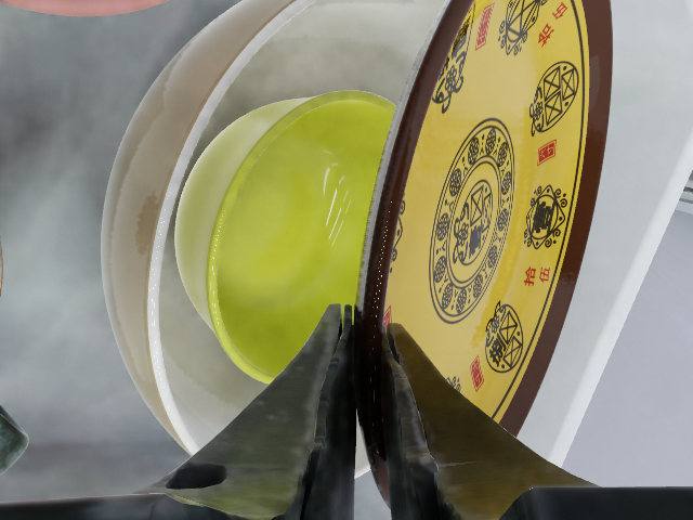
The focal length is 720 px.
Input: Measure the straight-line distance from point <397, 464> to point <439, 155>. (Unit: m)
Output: Around 0.076 metres.
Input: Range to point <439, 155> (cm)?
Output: 16.4 centimetres or so.
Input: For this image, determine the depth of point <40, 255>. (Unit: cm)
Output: It's 25.6 centimetres away.
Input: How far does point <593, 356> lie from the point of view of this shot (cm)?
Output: It's 32.8 centimetres away.
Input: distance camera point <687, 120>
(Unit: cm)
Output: Depth: 33.5 centimetres.
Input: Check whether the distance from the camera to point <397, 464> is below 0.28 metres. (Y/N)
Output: Y.
